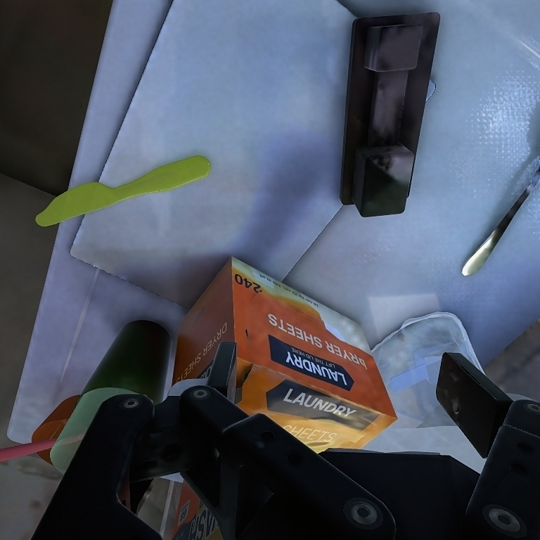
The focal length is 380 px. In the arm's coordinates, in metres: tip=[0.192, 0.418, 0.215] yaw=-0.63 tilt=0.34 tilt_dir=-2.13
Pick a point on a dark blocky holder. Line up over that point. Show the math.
Dark blocky holder: at (408, 50)
Where the gripper would land: (299, 192)
Gap right in the picture ~ 0.054 m
Gap up in the picture ~ 0.115 m
Picture right, in the arm's axes = (cos(yaw), sin(yaw)) = (cos(-0.63), sin(-0.63)) = (0.808, -0.589)
Picture up, in the arm's axes = (-sin(yaw), cos(yaw)) = (0.589, 0.808)
Move = gap right * picture right + gap up * picture up = 0.054 * (0.808, -0.589) + 0.115 * (0.589, 0.808) = (0.111, 0.061) m
New position = tip + move = (0.192, 0.418) + (0.111, 0.061) = (0.303, 0.479) m
Distance to move = sqrt(0.111**2 + 0.061**2) = 0.127 m
Lined up before moving (within 0.02 m)? 0.127 >= 0.02, so no
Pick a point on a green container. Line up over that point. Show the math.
Green container: at (145, 375)
Where the gripper would land: (299, 192)
Gap right in the picture ~ -0.136 m
Gap up in the picture ~ -0.160 m
Picture right, in the arm's axes = (cos(yaw), sin(yaw)) = (cos(-0.63), sin(-0.63)) = (0.808, -0.589)
Picture up, in the arm's axes = (-sin(yaw), cos(yaw)) = (0.589, 0.808)
Move = gap right * picture right + gap up * picture up = -0.136 * (0.808, -0.589) + (-0.160) * (0.589, 0.808) = (-0.204, -0.049) m
New position = tip + move = (0.192, 0.418) + (-0.204, -0.049) = (-0.012, 0.369) m
Distance to move = sqrt((-0.204)**2 + (-0.049)**2) = 0.210 m
Lined up before moving (within 0.02 m)? 0.210 >= 0.02, so no
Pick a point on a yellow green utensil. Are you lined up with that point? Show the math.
Yellow green utensil: at (93, 195)
Where the gripper would land: (299, 192)
Gap right in the picture ~ -0.180 m
Gap up in the picture ~ -0.011 m
Picture right, in the arm's axes = (cos(yaw), sin(yaw)) = (cos(-0.63), sin(-0.63)) = (0.808, -0.589)
Picture up, in the arm's axes = (-sin(yaw), cos(yaw)) = (0.589, 0.808)
Move = gap right * picture right + gap up * picture up = -0.180 * (0.808, -0.589) + (-0.011) * (0.589, 0.808) = (-0.152, 0.097) m
New position = tip + move = (0.192, 0.418) + (-0.152, 0.097) = (0.040, 0.515) m
Distance to move = sqrt((-0.152)**2 + 0.097**2) = 0.180 m
Lined up (within 0.02 m)? 0.180 >= 0.02, so no
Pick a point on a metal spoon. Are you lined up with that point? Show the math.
Metal spoon: at (475, 266)
Where the gripper would land: (299, 192)
Gap right in the picture ~ 0.190 m
Gap up in the picture ~ -0.072 m
Picture right, in the arm's axes = (cos(yaw), sin(yaw)) = (cos(-0.63), sin(-0.63)) = (0.808, -0.589)
Picture up, in the arm's axes = (-sin(yaw), cos(yaw)) = (0.589, 0.808)
Move = gap right * picture right + gap up * picture up = 0.190 * (0.808, -0.589) + (-0.072) * (0.589, 0.808) = (0.111, -0.170) m
New position = tip + move = (0.192, 0.418) + (0.111, -0.170) = (0.303, 0.248) m
Distance to move = sqrt(0.111**2 + (-0.170)**2) = 0.203 m
Lined up (within 0.02 m)? 0.203 >= 0.02, so no
